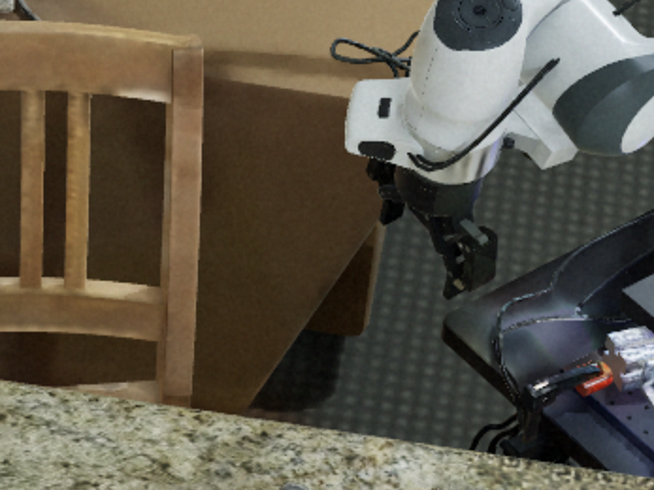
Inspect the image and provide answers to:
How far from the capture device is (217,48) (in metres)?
3.442

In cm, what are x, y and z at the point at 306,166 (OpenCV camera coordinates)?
(-2.5, -9.3, 348.5)

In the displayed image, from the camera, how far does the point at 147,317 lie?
307.8 centimetres

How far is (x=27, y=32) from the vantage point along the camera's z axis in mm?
2882

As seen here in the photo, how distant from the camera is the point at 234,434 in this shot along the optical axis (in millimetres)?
2606

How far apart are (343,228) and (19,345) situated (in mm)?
505

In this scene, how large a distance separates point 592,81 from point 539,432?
0.763 meters

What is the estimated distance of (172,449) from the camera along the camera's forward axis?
8.484 ft

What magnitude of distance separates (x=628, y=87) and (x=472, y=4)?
0.460 ft

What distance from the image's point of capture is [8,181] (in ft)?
11.738

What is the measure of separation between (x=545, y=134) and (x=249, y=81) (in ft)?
3.261

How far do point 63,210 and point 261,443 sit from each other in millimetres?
1058

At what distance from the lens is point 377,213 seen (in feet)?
11.625

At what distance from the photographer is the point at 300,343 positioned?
4075 millimetres

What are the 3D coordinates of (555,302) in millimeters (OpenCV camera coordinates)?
(241, 61, 3104)

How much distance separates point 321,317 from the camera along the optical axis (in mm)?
3918

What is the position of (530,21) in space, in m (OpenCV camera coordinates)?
(0.162, -0.177, 2.331)
